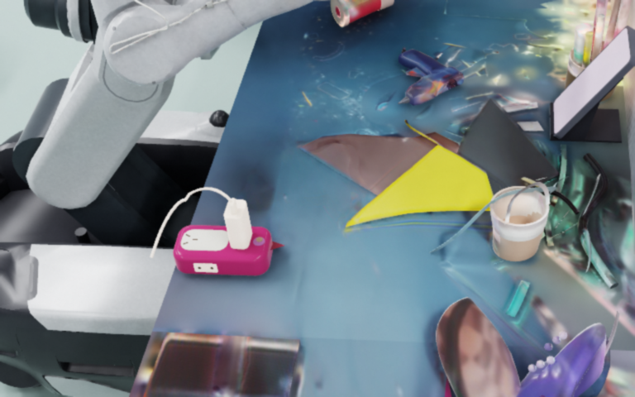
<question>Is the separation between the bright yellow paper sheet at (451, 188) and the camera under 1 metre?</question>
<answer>No</answer>
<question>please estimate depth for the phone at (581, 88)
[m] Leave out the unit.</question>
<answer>1.34</answer>
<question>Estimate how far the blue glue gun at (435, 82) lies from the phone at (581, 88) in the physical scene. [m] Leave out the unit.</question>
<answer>0.22</answer>
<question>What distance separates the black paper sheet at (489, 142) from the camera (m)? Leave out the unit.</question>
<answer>1.37</answer>
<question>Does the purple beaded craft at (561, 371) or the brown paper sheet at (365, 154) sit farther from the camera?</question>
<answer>brown paper sheet</answer>
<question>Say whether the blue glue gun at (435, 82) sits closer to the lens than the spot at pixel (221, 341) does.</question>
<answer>No</answer>
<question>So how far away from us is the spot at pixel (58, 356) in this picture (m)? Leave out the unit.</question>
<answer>1.85</answer>
